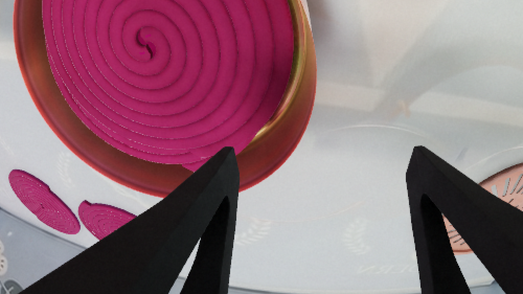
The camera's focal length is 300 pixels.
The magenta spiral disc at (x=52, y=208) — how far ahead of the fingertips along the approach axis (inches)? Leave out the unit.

3.1

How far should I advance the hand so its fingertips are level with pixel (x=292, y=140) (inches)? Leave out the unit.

1.6

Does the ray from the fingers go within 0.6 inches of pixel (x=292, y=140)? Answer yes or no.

No.

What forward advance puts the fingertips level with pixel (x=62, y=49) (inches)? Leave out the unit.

1.6

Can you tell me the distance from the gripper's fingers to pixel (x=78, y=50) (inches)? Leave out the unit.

4.8

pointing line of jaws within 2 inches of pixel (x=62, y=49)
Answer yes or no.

No.

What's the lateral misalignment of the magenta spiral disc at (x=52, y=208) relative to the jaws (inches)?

12.9 to the left

